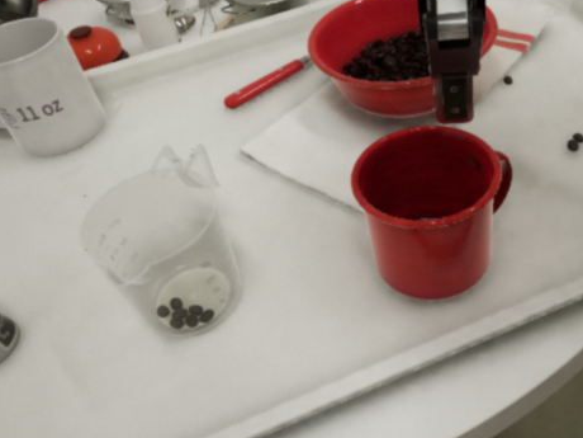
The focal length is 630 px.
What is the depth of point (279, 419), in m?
0.34
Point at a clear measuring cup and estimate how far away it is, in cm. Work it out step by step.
Pixel: (143, 246)
Edges: (127, 177), (230, 313)
Size in the image = √((230 − 127)² + (313 − 177)²) = 171 px
Actual size ≈ 10.8 cm
Distance from the camera = focal length × actual size / size in the image = 630 × 10.8 / 171 = 39.8 cm
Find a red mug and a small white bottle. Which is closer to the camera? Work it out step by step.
Red mug: pixel (415, 183), depth ≈ 43.7 cm
Small white bottle: pixel (145, 0), depth ≈ 64.8 cm
Depths: 43.7 < 64.8
Answer: red mug
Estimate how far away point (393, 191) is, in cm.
43.3
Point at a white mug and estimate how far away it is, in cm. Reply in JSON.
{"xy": [47, 92], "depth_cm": 53.2}
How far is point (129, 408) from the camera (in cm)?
37.7
